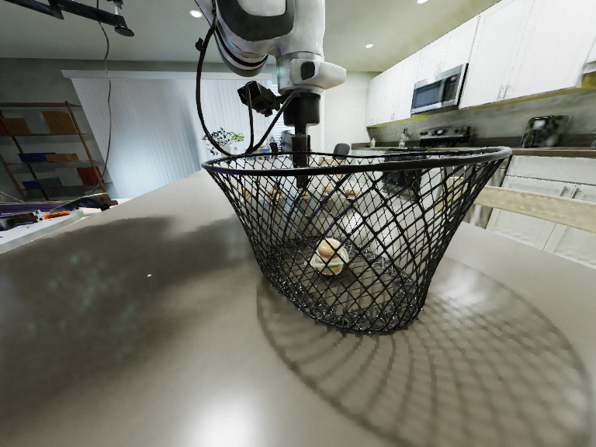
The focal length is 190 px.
Judging by eye, point (566, 340) is 4.6 inches from the camera.
Of the pair the wooden chair located at (496, 199) and the black mesh basket located at (494, 157), the one farther out is the wooden chair.
The camera is separated from point (285, 8) by 10.9 inches.
Going straight from the black mesh basket located at (494, 157) to the wooden chair located at (496, 199) covers 20.2 inches.
From the viewpoint of this photo, point (31, 258) is 9.3 inches away.
